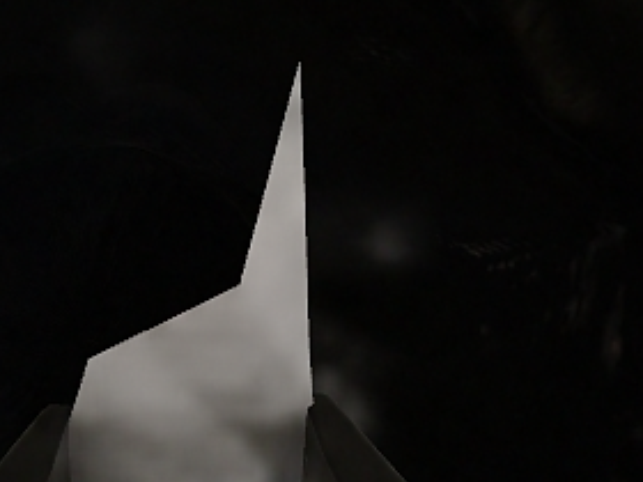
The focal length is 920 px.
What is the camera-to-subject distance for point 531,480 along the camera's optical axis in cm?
17.8

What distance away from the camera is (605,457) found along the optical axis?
16.4 cm

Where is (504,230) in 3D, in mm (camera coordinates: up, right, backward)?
(2, 34, -184)

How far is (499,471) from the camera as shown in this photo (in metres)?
0.18

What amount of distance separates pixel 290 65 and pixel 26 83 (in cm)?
9.3

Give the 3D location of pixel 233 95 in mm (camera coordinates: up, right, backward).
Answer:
(35, -22, -223)

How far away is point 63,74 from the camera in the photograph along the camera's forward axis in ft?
0.74

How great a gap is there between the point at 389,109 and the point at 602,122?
40mm

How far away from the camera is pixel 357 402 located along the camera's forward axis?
9.79 inches

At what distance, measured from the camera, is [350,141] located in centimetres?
19.7

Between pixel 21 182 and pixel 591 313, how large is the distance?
234 mm

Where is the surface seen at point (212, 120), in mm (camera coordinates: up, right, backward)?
(32, -29, -245)

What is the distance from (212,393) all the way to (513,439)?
10.1 cm

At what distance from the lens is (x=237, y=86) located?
0.22 meters

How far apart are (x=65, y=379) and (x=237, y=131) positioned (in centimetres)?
15.8

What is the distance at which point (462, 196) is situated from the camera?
0.18 metres

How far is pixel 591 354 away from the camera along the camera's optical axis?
0.17 metres
